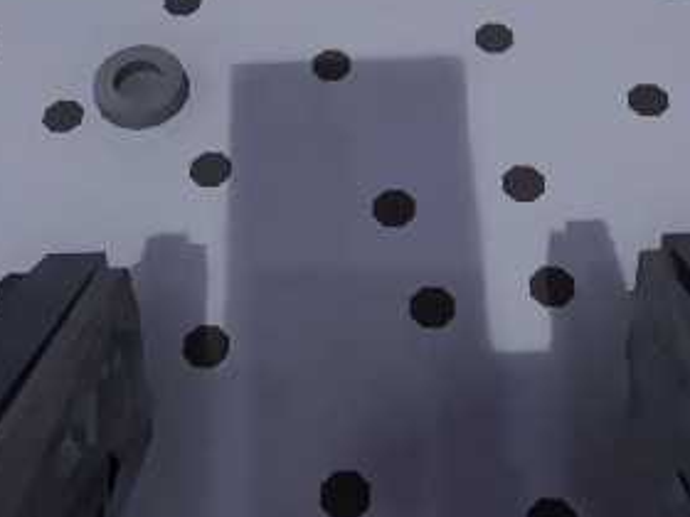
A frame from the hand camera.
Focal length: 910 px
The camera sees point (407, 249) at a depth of 10.1 centimeters.
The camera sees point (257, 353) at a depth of 9.6 centimeters.
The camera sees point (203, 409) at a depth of 9.3 centimeters.
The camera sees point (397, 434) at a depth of 9.1 centimeters.
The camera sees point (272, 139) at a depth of 10.9 centimeters.
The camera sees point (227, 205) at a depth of 10.5 centimeters.
